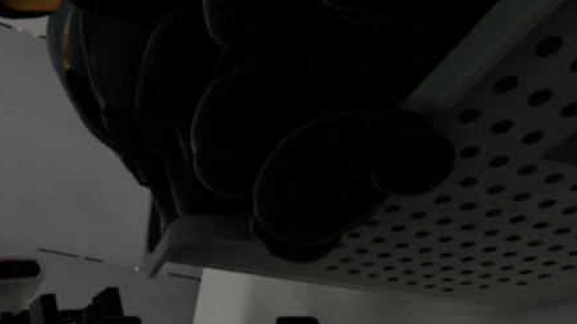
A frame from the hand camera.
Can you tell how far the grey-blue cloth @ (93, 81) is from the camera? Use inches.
6.0
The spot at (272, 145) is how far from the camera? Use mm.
114
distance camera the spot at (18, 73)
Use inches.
30.5
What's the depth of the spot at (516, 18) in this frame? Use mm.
87
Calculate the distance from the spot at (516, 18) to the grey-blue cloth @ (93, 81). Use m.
0.128
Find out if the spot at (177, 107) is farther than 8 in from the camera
No.
